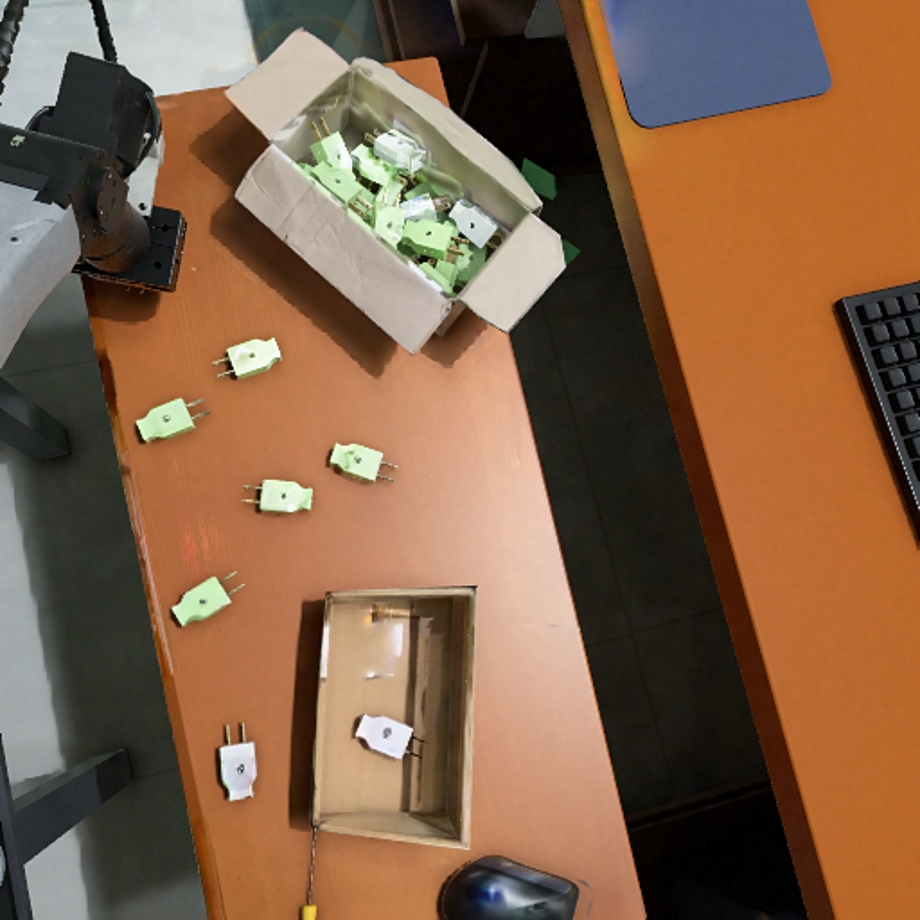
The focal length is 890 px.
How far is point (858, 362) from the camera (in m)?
0.723
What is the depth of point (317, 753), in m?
0.719
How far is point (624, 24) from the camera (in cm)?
74.8
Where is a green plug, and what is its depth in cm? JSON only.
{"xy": [245, 362], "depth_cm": 80.8}
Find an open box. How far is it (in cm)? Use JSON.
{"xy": [406, 680], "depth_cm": 77.9}
